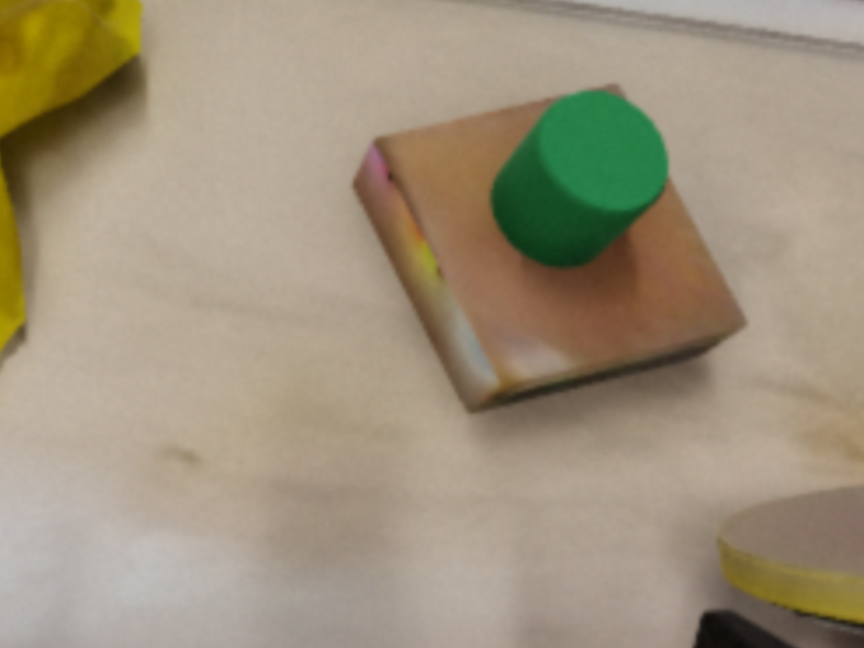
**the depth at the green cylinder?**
208 millimeters.

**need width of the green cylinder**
37 millimeters.

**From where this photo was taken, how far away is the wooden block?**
230 millimeters.

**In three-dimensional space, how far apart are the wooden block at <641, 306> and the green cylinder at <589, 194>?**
35 millimeters.

